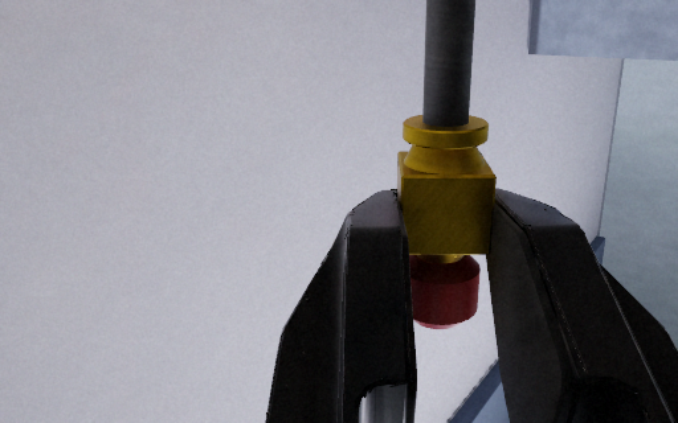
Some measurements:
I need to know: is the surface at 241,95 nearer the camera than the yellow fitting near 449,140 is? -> No.
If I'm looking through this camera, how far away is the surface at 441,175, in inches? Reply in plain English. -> The depth of the surface at 441,175 is 3.7 inches.
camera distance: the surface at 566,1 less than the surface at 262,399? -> No.
